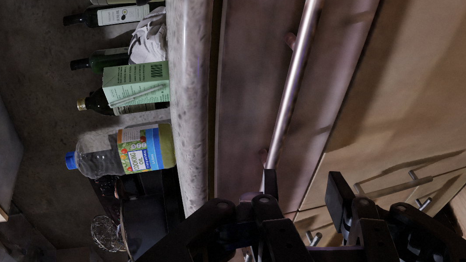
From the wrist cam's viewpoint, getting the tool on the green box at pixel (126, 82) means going up.
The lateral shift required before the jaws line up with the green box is 227 mm left.
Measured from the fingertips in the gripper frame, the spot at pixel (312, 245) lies 64 mm right, 237 mm down and 232 mm forward.
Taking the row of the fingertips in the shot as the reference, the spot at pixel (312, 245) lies below it.
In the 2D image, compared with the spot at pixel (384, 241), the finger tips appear higher.
